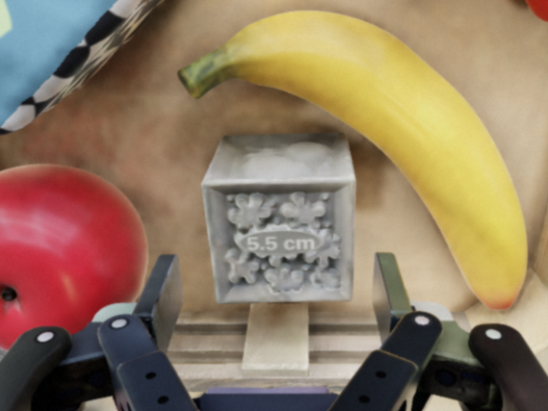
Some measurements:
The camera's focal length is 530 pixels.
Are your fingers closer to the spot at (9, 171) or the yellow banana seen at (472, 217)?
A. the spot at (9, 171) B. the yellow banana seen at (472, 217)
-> B. the yellow banana seen at (472, 217)
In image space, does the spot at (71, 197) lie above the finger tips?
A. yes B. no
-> A. yes
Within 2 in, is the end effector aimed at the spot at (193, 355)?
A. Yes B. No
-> B. No
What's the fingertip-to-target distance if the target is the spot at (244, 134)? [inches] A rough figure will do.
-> 3 in
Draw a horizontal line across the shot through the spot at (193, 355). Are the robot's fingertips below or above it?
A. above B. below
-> A. above
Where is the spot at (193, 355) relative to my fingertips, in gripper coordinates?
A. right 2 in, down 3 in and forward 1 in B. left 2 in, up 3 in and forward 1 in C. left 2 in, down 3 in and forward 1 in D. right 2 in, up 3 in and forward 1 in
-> C. left 2 in, down 3 in and forward 1 in
